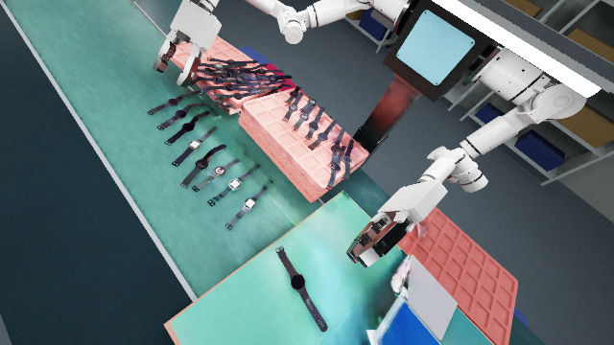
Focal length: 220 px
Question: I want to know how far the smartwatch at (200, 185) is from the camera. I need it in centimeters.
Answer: 79.1 centimeters

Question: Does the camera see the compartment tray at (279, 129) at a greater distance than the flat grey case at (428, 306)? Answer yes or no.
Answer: yes

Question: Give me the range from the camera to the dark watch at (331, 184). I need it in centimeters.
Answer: 80.0 centimeters

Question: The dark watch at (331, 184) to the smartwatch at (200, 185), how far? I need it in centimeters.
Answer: 47.2 centimeters

